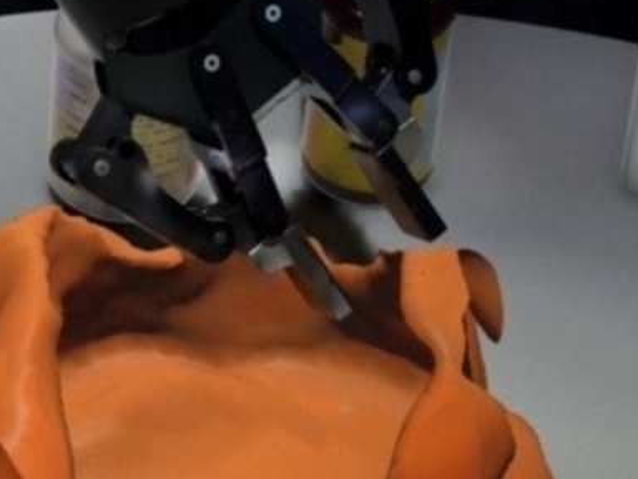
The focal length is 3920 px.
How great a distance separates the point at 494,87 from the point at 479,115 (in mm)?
19

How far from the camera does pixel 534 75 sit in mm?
1512

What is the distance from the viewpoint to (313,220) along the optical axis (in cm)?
143.2

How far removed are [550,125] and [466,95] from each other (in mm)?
35

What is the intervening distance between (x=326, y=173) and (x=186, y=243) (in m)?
0.210

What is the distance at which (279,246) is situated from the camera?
1251 millimetres

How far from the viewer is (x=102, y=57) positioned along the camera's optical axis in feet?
3.997

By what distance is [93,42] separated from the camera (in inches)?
47.83

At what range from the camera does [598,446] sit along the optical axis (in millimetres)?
1353

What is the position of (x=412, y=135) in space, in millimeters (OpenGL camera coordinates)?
(30, 33, -1264)

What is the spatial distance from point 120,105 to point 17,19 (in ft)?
0.971

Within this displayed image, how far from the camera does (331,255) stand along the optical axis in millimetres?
1418

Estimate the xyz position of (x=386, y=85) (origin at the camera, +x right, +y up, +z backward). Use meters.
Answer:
(0.022, 0.049, -1.258)

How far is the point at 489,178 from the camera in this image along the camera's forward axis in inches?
57.50

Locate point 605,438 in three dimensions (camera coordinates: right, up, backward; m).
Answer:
(0.099, -0.069, -1.356)

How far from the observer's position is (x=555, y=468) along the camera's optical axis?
134.2 centimetres
